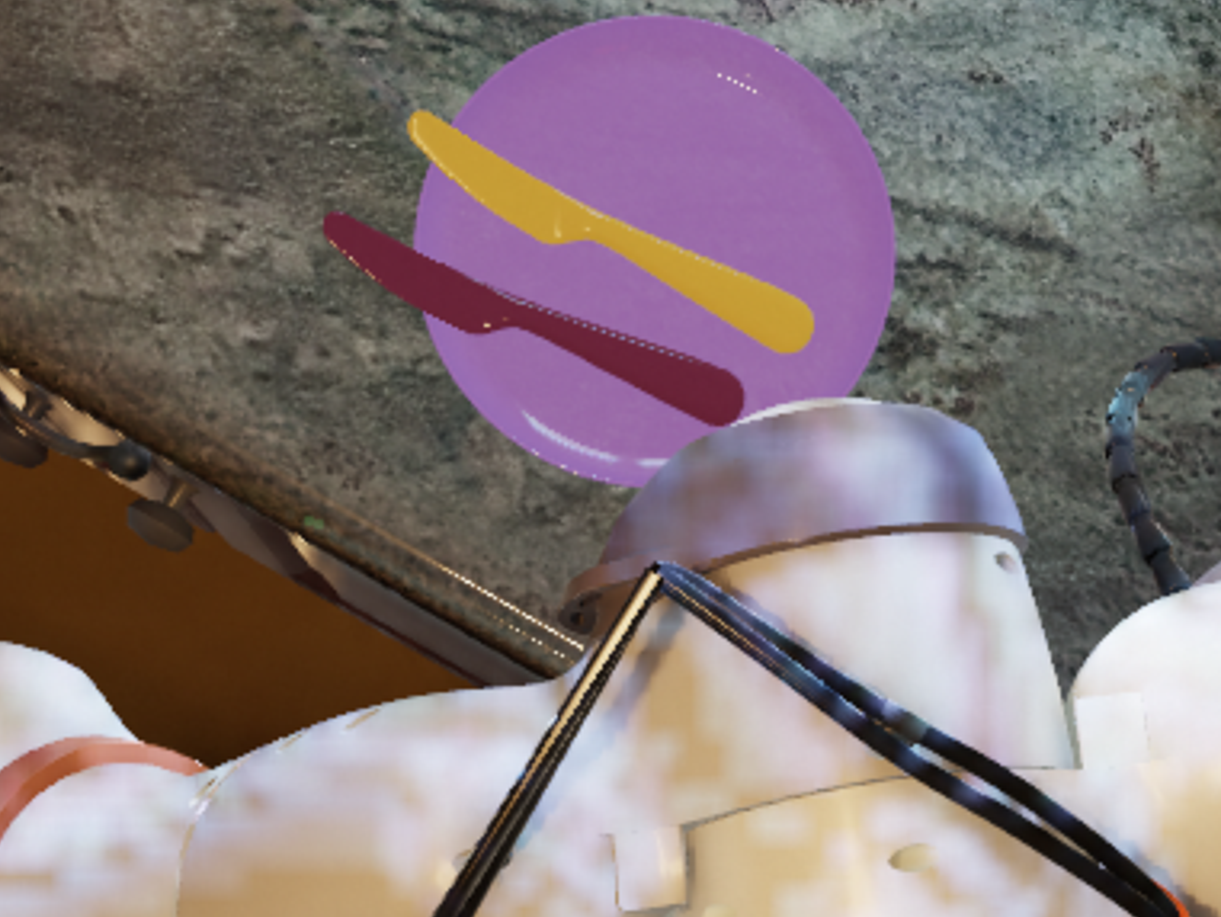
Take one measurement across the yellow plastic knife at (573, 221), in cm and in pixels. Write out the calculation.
True span ≈ 17.1 cm
Endpoints: (410, 139), (807, 339)
Span in the image = sqrt((807 - 410)^2 + (339 - 139)^2) = 445 px
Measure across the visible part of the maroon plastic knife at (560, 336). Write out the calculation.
True span ≈ 17.1 cm
Endpoints: (327, 240), (739, 410)
Span in the image = sqrt((739 - 327)^2 + (410 - 240)^2) = 446 px
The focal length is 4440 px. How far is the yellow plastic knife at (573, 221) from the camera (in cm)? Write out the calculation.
Distance from the camera = focal length * true span / span in the image = 4440 * 17.1 / 445 = 170.6 cm
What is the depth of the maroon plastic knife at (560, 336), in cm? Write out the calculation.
Distance from the camera = focal length * true span / span in the image = 4440 * 17.1 / 446 = 170.2 cm
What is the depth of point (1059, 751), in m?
1.139
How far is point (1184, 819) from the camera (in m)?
1.139
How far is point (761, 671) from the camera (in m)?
1.116
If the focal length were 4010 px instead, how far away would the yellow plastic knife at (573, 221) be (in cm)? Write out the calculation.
Distance from the camera = focal length * true span / span in the image = 4010 * 17.1 / 445 = 154.1 cm
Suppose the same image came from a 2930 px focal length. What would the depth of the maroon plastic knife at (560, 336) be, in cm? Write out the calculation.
Distance from the camera = focal length * true span / span in the image = 2930 * 17.1 / 446 = 112.3 cm
